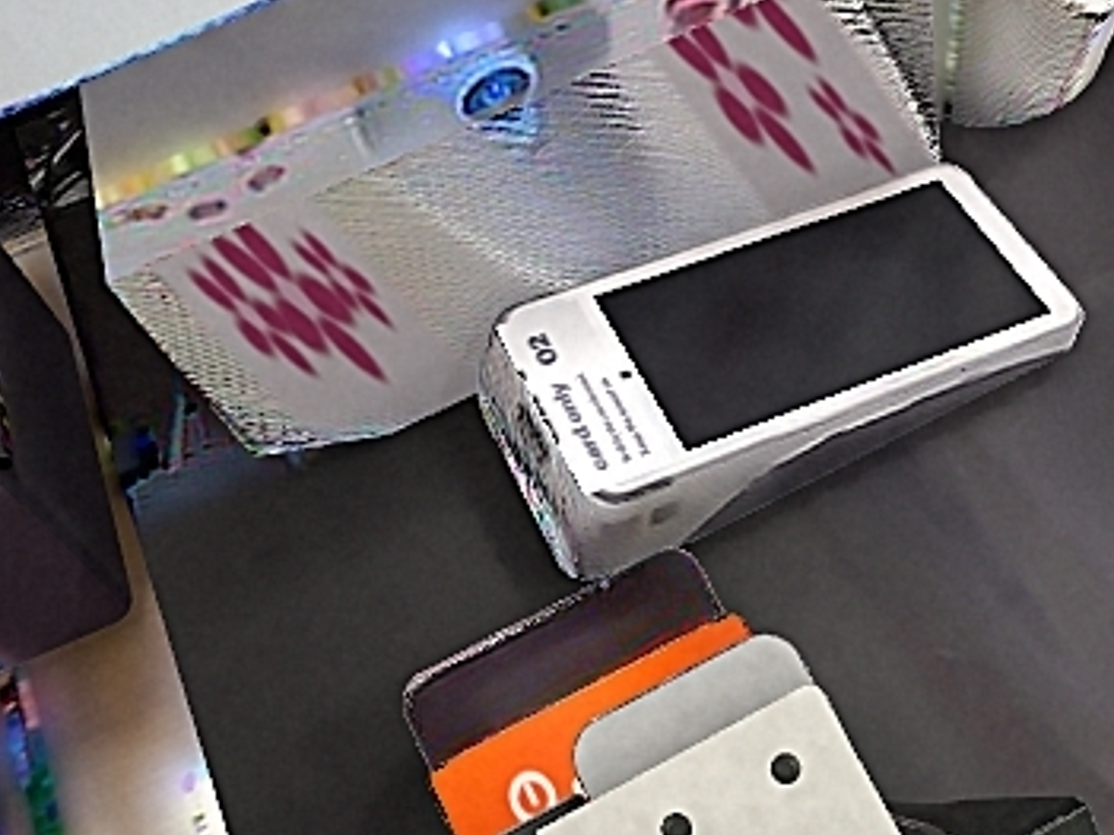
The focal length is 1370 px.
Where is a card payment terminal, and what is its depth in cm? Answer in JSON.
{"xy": [947, 312], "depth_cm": 41.1}
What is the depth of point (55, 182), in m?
0.524
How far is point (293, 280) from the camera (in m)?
0.351
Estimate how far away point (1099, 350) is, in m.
0.432
